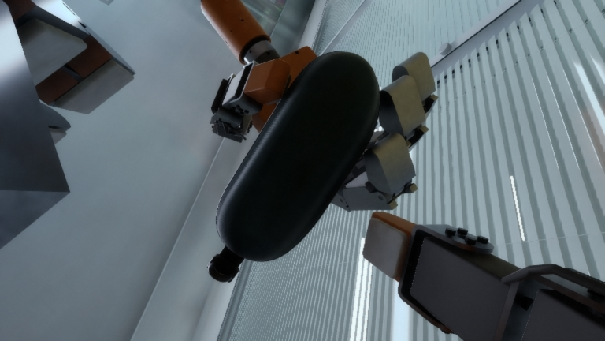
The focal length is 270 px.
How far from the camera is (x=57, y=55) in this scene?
2.73 inches

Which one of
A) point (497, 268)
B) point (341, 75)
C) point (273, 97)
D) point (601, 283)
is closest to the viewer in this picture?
point (601, 283)

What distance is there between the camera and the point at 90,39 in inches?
3.75

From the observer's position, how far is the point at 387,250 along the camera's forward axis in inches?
5.11

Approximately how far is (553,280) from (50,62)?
147mm

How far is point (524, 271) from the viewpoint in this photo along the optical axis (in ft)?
0.26

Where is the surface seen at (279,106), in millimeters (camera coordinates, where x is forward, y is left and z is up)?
(198, 17, 47)

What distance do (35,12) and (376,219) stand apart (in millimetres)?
138

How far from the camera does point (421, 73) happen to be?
8.94 inches

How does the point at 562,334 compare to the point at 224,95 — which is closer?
the point at 562,334

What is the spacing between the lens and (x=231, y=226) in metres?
0.18

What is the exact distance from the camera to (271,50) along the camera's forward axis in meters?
0.34

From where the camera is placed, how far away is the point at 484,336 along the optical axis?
0.09 meters

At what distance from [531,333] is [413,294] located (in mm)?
44

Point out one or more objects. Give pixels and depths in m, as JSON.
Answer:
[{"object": "black glasses case", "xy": [322, 121], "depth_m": 0.172}]

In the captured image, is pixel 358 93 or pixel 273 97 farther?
pixel 273 97

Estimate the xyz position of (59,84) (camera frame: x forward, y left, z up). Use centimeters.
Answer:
(9.6, 8.7, 3.1)
